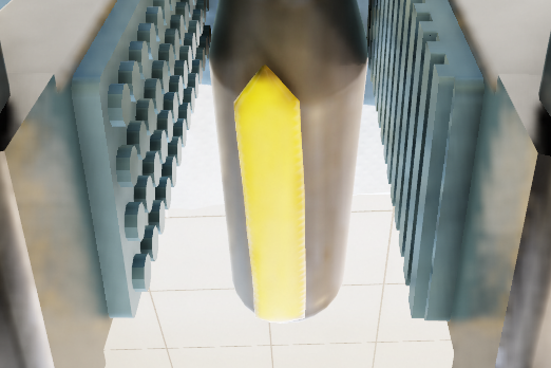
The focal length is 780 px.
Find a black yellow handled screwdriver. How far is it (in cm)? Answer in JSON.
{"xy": [289, 66], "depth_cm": 10.2}
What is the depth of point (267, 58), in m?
0.101
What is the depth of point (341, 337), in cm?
187.3
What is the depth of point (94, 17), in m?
0.061
